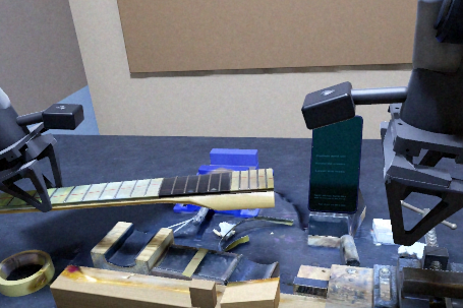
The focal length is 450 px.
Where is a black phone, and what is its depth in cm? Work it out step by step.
Position in the image: (335, 179)
Edge pixels: (310, 161), (360, 165)
Apparent size = sqrt((360 - 310)^2 + (165 - 161)^2) = 50 px
Physical size: about 7.3 cm
Depth = focal length * physical size / apparent size = 450 * 7.3 / 50 = 65.7 cm
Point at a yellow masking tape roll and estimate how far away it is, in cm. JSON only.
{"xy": [36, 285], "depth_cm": 70.0}
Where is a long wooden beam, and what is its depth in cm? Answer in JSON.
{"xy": [140, 303], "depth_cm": 59.7}
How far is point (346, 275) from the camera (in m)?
0.59
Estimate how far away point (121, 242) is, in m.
0.71
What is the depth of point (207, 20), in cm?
131.3
